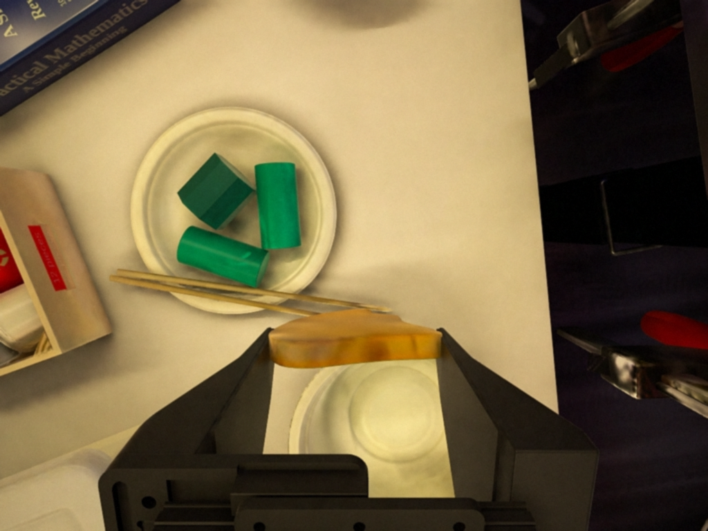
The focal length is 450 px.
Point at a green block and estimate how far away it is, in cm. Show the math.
Position in the image: (222, 180)
Endpoints: (195, 172), (238, 213)
Apparent size = √((238 − 195)² + (213 − 172)²) = 59 px
Actual size ≈ 4.0 cm
Distance from the camera = focal length × actual size ÷ apparent size = 450 × 4.0 ÷ 59 = 30.5 cm
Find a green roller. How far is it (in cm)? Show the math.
Position in the image: (283, 220)
Endpoints: (274, 162), (281, 248)
Apparent size = √((281 − 274)² + (248 − 162)²) = 86 px
Actual size ≈ 5.9 cm
Distance from the camera = focal length × actual size ÷ apparent size = 450 × 5.9 ÷ 86 = 30.9 cm
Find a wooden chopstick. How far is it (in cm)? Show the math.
Position in the image: (133, 274)
Endpoints: (116, 271), (392, 309)
Apparent size = √((392 − 116)² + (309 − 271)²) = 279 px
Actual size ≈ 20.4 cm
Distance from the camera = focal length × actual size ÷ apparent size = 450 × 20.4 ÷ 279 = 32.9 cm
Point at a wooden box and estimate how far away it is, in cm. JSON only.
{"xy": [64, 275], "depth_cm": 32.3}
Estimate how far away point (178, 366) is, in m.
0.358
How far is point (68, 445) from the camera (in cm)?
36.5
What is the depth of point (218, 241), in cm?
32.2
